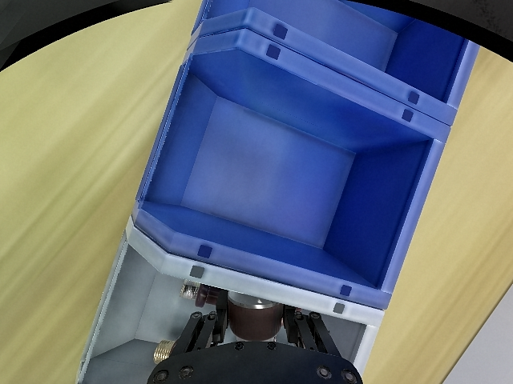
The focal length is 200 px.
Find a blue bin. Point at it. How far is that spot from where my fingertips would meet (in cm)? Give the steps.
Where the fingertips would meet: at (255, 304), depth ≈ 15.5 cm
Blue bin: at (298, 185), depth ≈ 19.4 cm
Forward = object depth - fingertip depth = 19.4 - 15.5 = 3.9 cm
Right of the fingertips ≈ 4.0 cm
Down from the fingertips ≈ -9.1 cm
Distance = √(forward² + right² + down²) = √(3.9² + 4.0² + (-9.1)²) = 10.7 cm
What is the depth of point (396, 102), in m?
0.122
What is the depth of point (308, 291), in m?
0.121
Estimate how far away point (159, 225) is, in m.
0.114
